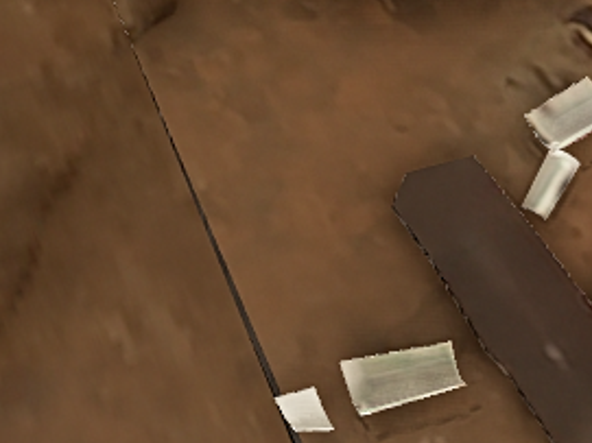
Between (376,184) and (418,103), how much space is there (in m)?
0.027

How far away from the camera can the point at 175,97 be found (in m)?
0.464

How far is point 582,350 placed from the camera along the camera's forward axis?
41.2 centimetres

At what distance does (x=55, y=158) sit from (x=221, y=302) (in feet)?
0.209

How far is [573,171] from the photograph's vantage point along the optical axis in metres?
0.438

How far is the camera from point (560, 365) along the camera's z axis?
16.17 inches

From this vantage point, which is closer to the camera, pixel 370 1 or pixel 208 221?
pixel 208 221

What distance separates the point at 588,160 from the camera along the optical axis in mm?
442

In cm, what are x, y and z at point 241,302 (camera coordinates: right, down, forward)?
(-1.4, 2.1, 43.5)

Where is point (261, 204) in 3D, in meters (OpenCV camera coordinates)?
(-0.009, -0.005, 0.445)

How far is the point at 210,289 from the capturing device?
434 millimetres

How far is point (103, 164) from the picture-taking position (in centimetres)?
45.5

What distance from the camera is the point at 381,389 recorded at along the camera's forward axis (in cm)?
41.5

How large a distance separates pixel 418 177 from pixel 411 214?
11mm

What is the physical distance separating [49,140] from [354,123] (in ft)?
0.269

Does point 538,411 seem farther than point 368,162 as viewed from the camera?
No

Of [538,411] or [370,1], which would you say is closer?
[538,411]
